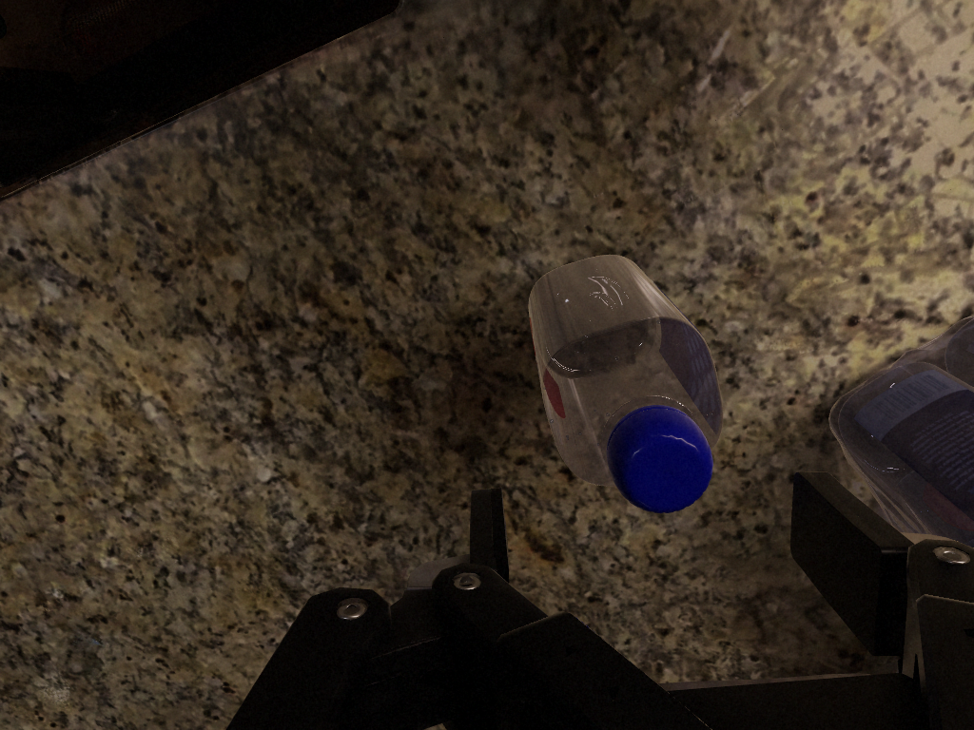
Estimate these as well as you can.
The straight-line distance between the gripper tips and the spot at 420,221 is 23.7 centimetres.
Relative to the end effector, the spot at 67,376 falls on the left.
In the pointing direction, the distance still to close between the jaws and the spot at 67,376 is 23.0 centimetres.
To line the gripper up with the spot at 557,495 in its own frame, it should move 0.6 centimetres to the right and 9.9 centimetres down.
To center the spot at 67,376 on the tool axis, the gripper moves 27.5 centimetres to the left and 2.3 centimetres down.
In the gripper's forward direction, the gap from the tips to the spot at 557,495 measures 23.6 centimetres.
